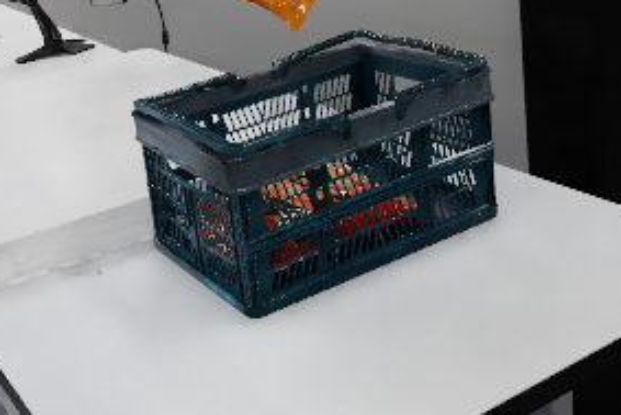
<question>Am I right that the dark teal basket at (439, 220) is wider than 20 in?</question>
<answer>no</answer>
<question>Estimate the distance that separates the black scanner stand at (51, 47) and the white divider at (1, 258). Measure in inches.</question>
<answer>45.2 in</answer>
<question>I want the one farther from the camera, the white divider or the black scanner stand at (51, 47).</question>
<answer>the black scanner stand</answer>
